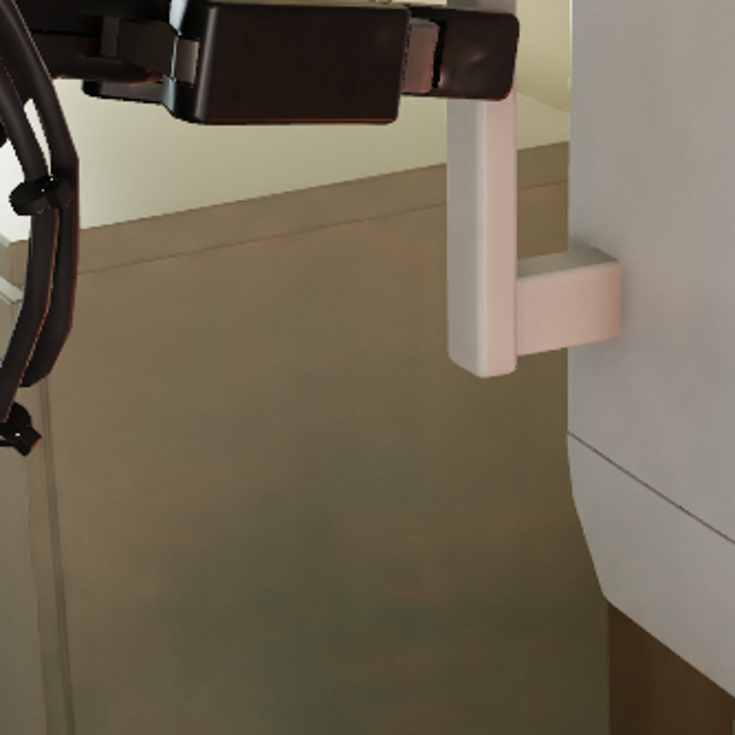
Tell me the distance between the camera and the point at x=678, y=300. around 0.74 m
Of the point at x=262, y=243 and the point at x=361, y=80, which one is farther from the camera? the point at x=262, y=243
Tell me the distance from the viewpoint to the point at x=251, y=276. around 1.92 m
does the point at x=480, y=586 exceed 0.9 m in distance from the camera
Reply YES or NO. YES
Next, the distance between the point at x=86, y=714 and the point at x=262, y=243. around 0.34 m
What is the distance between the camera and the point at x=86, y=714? around 1.96 m
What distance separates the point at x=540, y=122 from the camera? around 2.03 m
